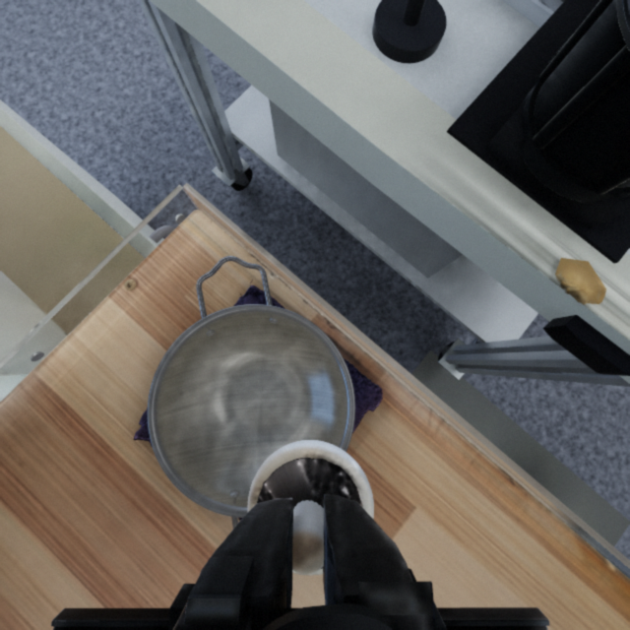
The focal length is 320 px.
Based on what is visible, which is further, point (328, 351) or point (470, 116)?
point (470, 116)

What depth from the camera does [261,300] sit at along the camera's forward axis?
0.19 m

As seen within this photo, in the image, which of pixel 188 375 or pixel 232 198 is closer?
pixel 188 375

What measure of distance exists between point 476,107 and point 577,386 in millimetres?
760

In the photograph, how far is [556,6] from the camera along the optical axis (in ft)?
0.88

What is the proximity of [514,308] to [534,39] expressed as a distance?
16.36 inches

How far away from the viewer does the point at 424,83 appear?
0.27 m

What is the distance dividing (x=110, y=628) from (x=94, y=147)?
3.259ft

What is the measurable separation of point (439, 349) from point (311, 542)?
69.6 centimetres

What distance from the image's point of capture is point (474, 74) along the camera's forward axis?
27.4 cm

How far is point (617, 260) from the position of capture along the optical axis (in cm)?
20.7

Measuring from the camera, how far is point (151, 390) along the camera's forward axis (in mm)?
155

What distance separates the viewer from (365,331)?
2.408 ft

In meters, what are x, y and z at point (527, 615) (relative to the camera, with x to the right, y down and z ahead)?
(0.043, 0.061, 0.065)

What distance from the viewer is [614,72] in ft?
0.45

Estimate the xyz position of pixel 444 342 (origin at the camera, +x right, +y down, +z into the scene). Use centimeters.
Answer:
(29.5, 6.2, 73.4)

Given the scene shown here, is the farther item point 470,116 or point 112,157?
point 112,157
